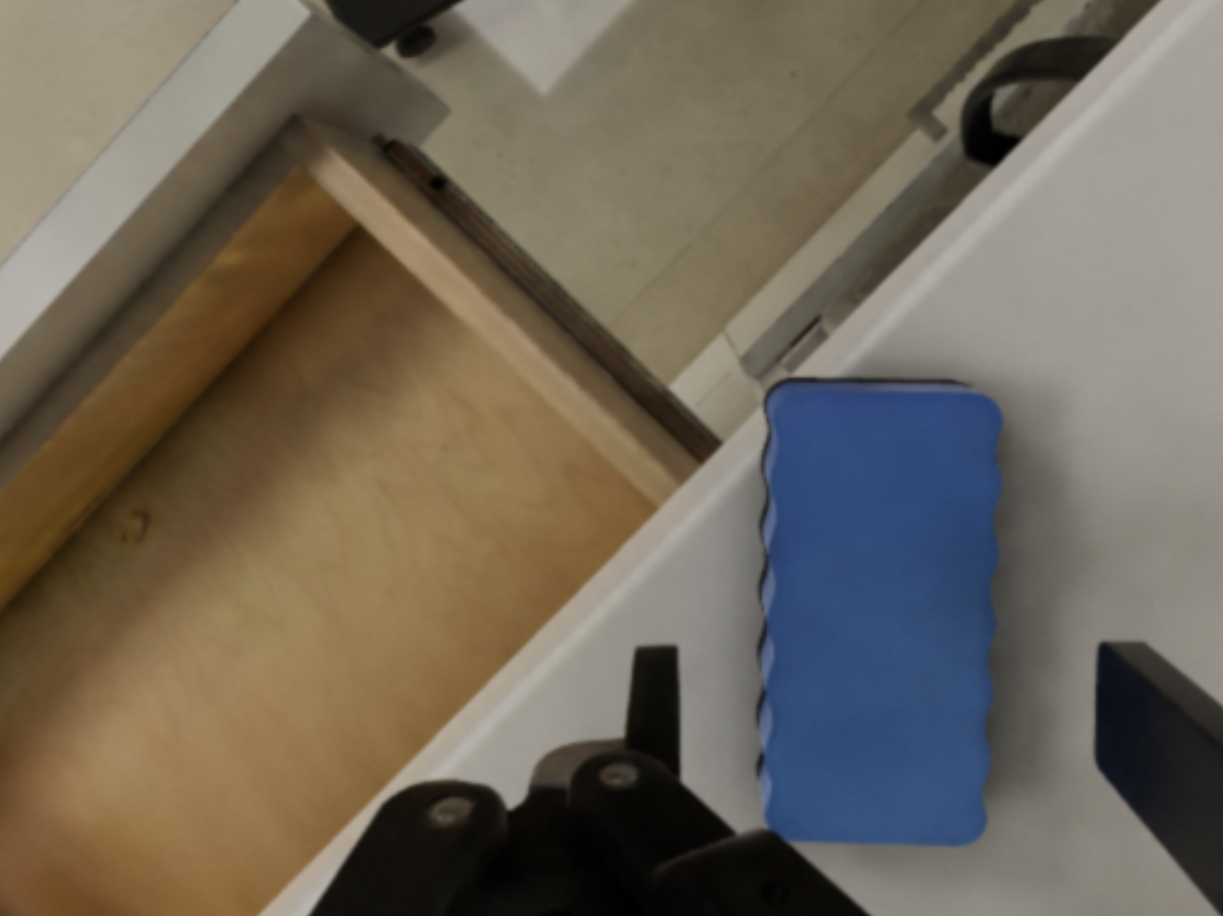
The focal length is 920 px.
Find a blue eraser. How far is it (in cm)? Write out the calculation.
Pixel: (923, 635)
Opposite edges: (869, 843), (884, 380)
Size in pixels = √((884 - 869)² + (843 - 380)²) = 463 px
True size ≈ 10.8 cm
Distance from the camera = focal length × true size / size in pixels = 920 × 10.8 / 463 = 21.5 cm
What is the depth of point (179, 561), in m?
0.409
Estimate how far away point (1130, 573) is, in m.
0.229
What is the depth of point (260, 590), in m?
0.409
